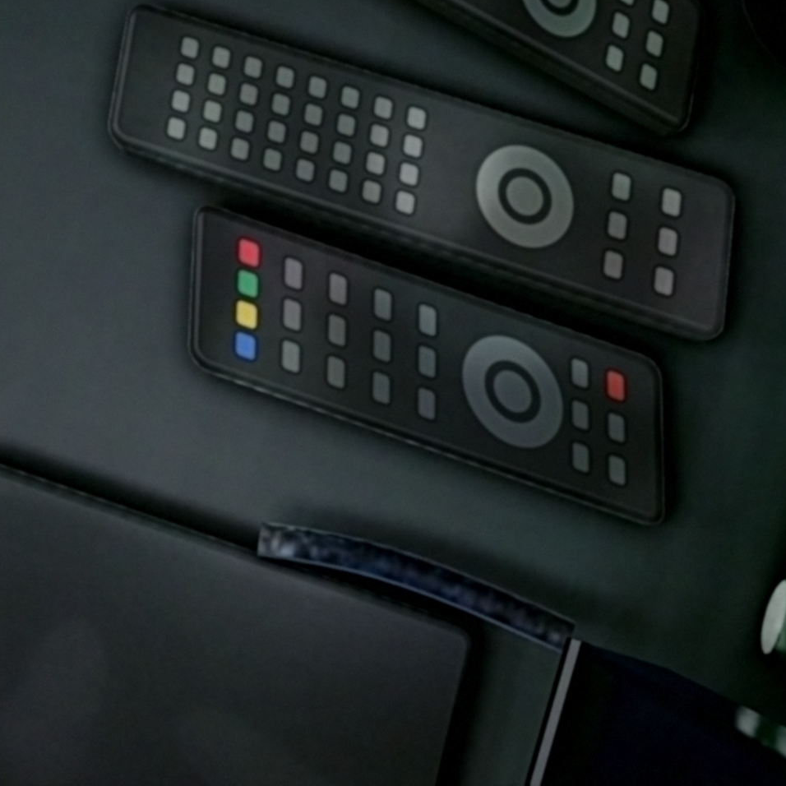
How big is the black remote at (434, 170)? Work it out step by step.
Real span ≈ 19.5 cm
Edge pixels: (118, 67), (728, 267)
Apparent span = sqrt((728 - 118)^2 + (267 - 67)^2) = 642 px
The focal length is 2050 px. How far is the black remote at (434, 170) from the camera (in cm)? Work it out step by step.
Depth = focal length * real span / apparent span = 2050 * 19.5 / 642 = 62.3 cm
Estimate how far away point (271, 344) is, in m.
0.621
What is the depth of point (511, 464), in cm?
61.4
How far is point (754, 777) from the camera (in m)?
0.310
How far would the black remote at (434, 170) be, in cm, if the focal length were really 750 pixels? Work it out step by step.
Depth = focal length * real span / apparent span = 750 * 19.5 / 642 = 22.8 cm
